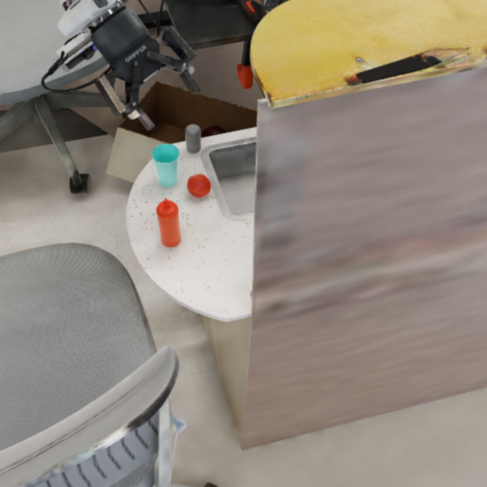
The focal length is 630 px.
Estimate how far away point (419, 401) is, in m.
1.370
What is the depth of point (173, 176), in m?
1.089
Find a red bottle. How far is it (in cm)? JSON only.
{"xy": [170, 241], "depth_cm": 100.5}
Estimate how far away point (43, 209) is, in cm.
182.8
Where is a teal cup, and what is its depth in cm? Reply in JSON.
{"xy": [168, 173], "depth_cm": 107.8}
